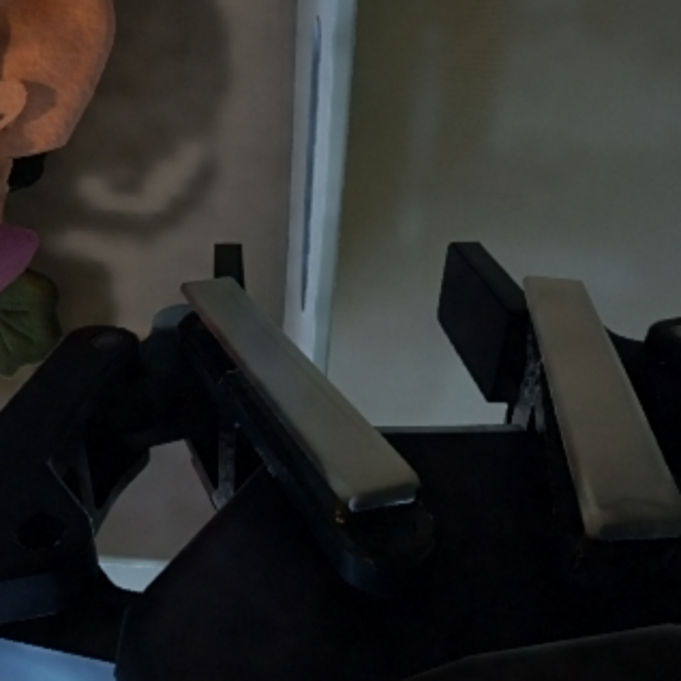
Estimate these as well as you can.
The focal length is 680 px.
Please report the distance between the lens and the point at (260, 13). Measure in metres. I'd say 0.307 meters.
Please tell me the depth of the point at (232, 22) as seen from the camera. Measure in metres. Around 0.308 meters.
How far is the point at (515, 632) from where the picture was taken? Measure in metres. The camera is 0.075 meters from the point at (515, 632).
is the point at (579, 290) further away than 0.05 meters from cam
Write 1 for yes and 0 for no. 1
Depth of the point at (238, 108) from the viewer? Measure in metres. Somewhere near 0.327 meters.
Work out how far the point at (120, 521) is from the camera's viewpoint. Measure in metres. The camera is 0.275 meters from the point at (120, 521).
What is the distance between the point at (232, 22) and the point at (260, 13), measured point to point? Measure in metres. About 0.013 meters apart.
